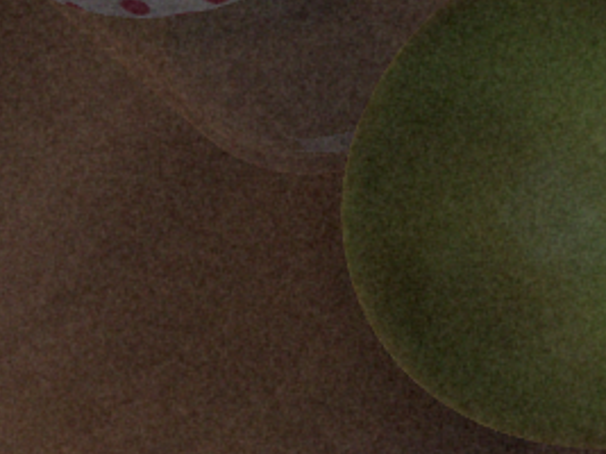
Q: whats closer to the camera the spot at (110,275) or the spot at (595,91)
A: The spot at (595,91)
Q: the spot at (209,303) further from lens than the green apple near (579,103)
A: Yes
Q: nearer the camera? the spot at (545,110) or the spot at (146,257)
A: The spot at (545,110)
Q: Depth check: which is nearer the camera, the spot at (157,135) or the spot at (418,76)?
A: The spot at (418,76)
